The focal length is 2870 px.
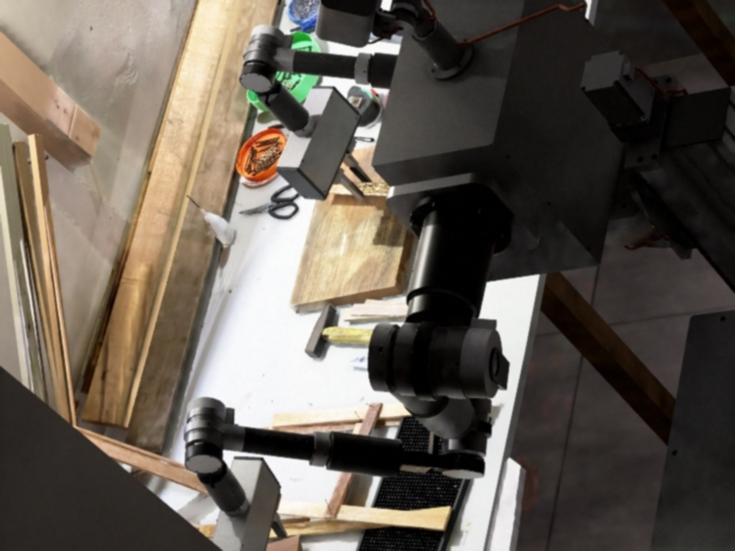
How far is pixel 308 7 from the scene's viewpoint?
4833mm

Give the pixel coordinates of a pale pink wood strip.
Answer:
[400,310]

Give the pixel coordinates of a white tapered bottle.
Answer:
(227, 231)

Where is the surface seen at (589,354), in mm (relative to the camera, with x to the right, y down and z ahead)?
(357, 127, 4628)

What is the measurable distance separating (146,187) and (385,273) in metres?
0.525

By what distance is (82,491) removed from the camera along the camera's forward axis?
3.432 m

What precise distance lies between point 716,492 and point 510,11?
1.015 meters

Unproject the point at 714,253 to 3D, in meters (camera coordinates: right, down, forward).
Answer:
(0.455, -0.028, 3.764)

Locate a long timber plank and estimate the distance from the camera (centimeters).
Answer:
[152,387], 447.1 centimeters

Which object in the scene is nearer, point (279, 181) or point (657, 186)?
point (657, 186)

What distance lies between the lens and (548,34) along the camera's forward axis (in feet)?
12.014

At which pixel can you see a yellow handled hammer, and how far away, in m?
(328, 315), 4.379 m

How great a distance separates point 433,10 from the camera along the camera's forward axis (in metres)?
3.568

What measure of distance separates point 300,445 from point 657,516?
77.4 cm

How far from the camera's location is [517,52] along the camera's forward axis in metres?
3.589

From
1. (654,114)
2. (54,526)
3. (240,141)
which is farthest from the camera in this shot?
(240,141)

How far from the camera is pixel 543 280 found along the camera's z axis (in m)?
4.218

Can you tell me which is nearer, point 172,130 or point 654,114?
point 654,114

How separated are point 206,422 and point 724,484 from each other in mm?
931

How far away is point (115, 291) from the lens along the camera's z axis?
15.019 feet

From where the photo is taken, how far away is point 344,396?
14.085 feet
